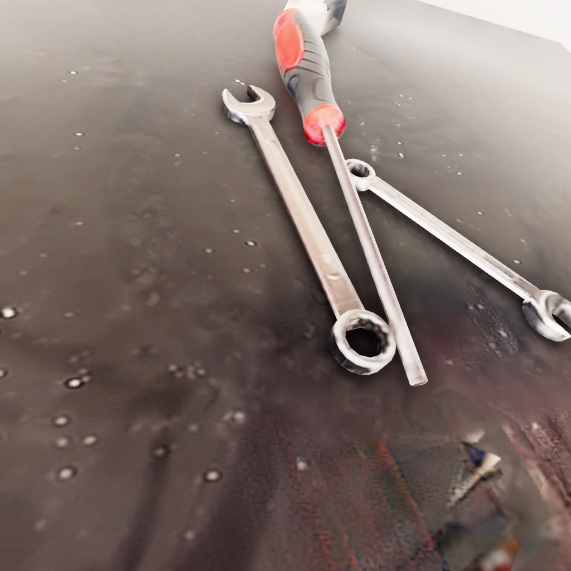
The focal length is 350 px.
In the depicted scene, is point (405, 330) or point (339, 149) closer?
point (405, 330)

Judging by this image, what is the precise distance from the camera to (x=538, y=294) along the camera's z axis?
0.172 meters

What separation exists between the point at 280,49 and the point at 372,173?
10.6 cm

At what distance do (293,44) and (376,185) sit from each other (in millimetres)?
106

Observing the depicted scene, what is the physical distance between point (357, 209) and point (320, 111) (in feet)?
0.216

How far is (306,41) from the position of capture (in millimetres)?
211

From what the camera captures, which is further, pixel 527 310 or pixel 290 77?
pixel 290 77

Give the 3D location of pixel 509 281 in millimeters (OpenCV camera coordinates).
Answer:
(111, -2, 172)

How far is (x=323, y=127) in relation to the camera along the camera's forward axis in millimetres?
197

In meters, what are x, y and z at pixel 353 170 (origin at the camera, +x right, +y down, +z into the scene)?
(0.039, -0.067, 0.201)

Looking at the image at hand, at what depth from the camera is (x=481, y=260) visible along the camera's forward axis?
0.176 meters

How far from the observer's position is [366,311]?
139 millimetres

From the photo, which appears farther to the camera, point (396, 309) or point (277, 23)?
point (277, 23)

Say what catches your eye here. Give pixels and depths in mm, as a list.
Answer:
- large silver wrench [260, 112]: 206 mm
- small silver wrench [549, 301]: 170 mm

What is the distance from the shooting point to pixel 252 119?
0.667ft

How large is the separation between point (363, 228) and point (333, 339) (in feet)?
0.185

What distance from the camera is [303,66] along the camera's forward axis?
206mm

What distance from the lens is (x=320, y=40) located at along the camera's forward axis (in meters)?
0.219
